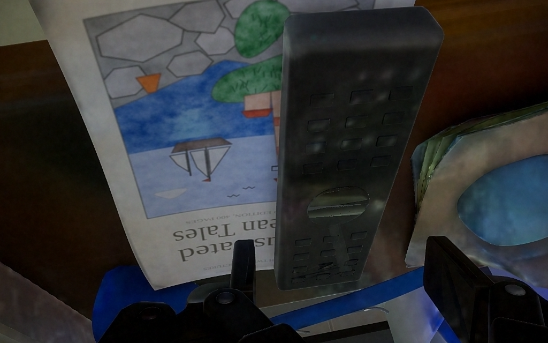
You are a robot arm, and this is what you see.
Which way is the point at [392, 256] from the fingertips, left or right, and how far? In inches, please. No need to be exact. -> 3 right
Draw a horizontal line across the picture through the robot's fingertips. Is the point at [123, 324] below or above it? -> below
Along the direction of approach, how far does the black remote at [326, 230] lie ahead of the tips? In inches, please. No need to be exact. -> 2
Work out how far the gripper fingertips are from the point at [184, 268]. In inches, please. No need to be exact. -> 5
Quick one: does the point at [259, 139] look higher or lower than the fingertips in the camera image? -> higher
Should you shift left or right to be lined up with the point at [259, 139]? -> left
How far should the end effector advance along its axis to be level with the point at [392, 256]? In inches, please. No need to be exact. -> 6
